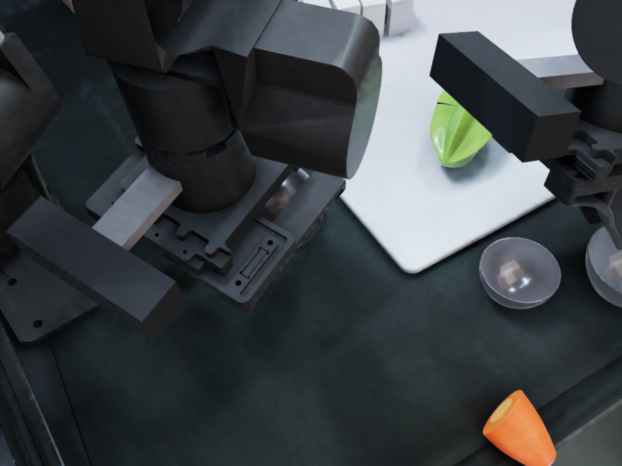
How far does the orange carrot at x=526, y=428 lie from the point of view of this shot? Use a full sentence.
Seen from the camera, the orange carrot at x=526, y=428 lies at a depth of 410 mm.

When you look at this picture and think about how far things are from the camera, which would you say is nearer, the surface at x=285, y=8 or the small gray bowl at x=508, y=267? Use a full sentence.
Between the surface at x=285, y=8 and the small gray bowl at x=508, y=267, the one that comes first in depth is the surface at x=285, y=8.

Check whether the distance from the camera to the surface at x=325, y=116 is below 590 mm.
Yep.

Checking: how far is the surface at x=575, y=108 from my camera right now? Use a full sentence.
Seen from the camera, the surface at x=575, y=108 lies at a depth of 347 mm.

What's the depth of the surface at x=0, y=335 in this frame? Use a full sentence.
From where the picture was taken, the surface at x=0, y=335 is about 454 mm away.

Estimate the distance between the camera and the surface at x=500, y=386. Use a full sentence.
The estimated depth of the surface at x=500, y=386 from the camera is 456 mm.

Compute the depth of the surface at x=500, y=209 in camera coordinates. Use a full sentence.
The distance from the camera to the surface at x=500, y=209 is 531 mm.

